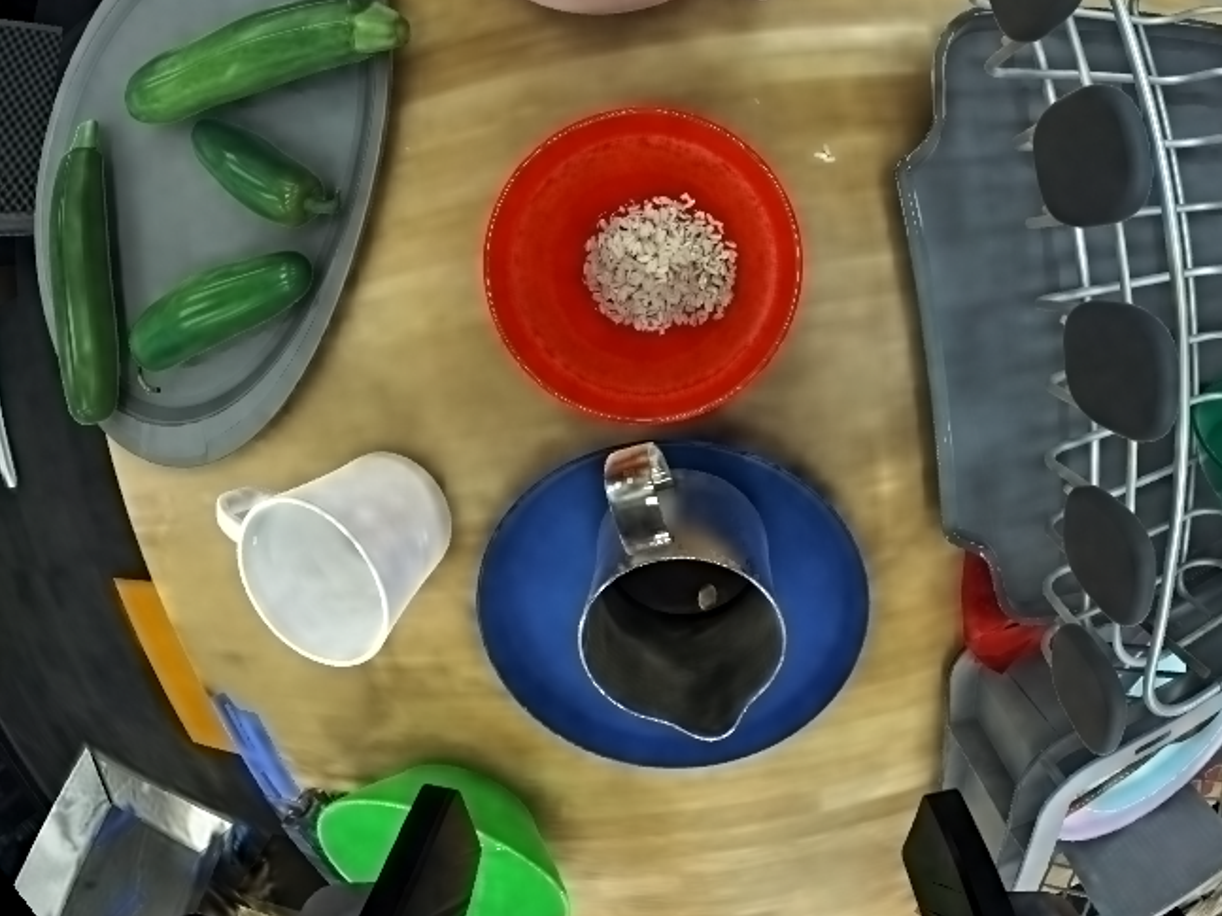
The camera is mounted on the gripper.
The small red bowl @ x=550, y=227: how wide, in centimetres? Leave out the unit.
11.1
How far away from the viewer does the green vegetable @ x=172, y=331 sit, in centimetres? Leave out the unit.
20.2
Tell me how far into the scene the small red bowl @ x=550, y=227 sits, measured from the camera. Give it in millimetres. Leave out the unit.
220
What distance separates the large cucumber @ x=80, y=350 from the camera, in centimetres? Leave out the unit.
19.8
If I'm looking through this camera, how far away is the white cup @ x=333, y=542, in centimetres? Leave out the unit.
24.0
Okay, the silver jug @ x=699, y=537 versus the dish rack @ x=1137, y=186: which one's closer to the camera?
dish rack
